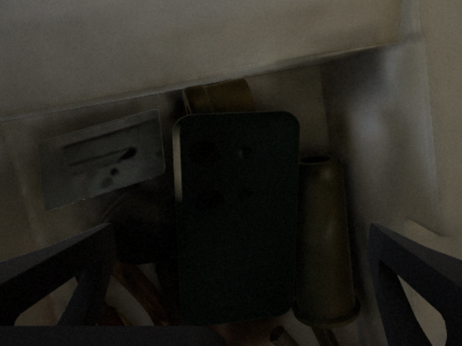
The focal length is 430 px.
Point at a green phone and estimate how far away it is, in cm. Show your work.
Location: (230, 189)
Opposite edges: (176, 220), (296, 216)
Size in the image = sqrt((296 - 176)^2 + (220 - 216)^2) = 120 px
Real size ≈ 8.2 cm
Depth = focal length * real size / size in the image = 430 * 8.2 / 120 = 29.4 cm
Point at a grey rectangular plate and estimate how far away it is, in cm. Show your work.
Location: (100, 147)
Opposite edges: (40, 177), (162, 142)
Size in the image = sqrt((162 - 40)^2 + (177 - 142)^2) = 127 px
Real size ≈ 8.4 cm
Depth = focal length * real size / size in the image = 430 * 8.4 / 127 = 28.4 cm
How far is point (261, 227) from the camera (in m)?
0.296
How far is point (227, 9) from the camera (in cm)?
17.2
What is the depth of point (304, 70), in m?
0.327
